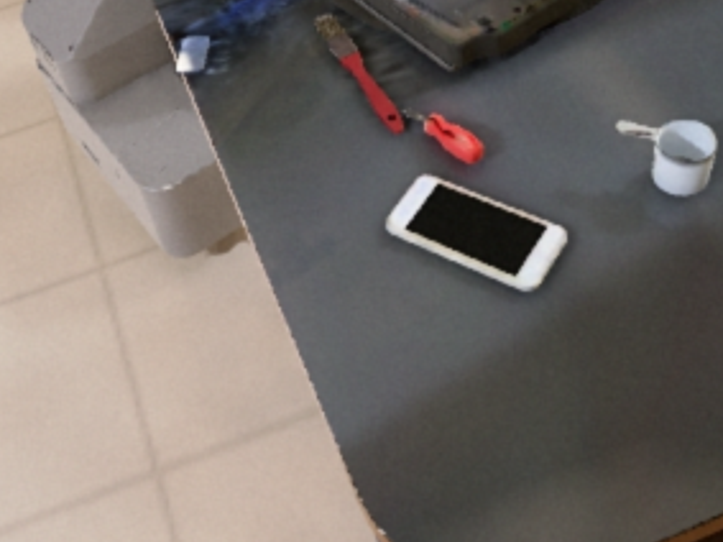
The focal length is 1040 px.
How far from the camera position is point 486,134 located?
1.004 meters

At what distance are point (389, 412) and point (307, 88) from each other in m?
0.384

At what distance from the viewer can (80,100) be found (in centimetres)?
184.6

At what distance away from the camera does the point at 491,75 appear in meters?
1.051

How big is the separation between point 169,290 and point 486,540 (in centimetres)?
121.9

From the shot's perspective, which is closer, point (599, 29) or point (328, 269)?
point (328, 269)

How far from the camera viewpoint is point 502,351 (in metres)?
0.863

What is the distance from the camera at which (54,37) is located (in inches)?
70.61

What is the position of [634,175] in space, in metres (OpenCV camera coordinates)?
(0.243, -0.087, 0.957)

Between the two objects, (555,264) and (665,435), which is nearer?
(665,435)

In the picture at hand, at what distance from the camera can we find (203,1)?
1.172 metres

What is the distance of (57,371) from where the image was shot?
1817mm

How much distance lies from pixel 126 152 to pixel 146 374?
385 mm

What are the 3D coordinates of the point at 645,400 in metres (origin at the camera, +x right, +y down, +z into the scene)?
(0.213, 0.096, 0.826)

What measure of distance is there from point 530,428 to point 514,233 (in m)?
0.180

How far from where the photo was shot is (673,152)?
95.7 cm

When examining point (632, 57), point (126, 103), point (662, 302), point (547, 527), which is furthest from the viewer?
point (126, 103)

